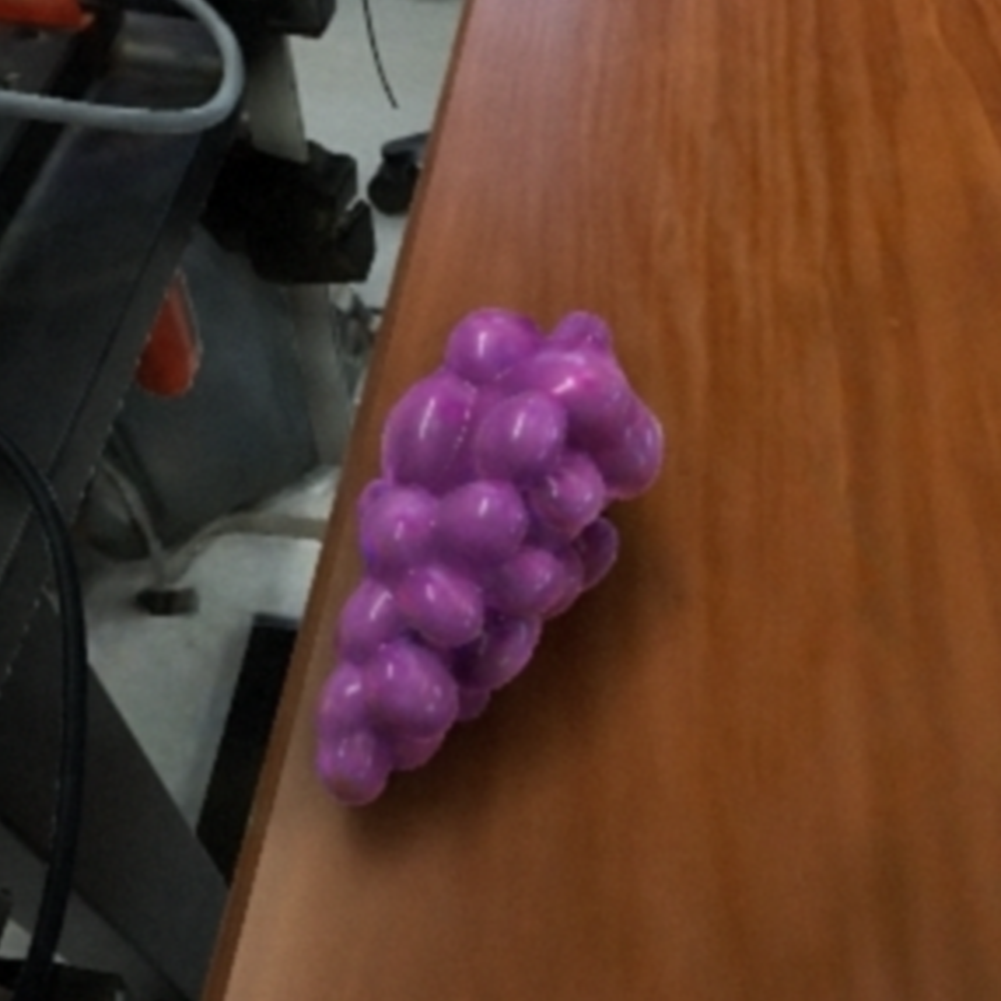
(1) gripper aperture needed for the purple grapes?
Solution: roughly 0.033m
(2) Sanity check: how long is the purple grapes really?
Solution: Maybe 0.067m.
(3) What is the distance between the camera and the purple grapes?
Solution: Depth: 0.144m.
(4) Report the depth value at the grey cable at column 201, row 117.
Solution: It's roughly 0.266m from the lens.
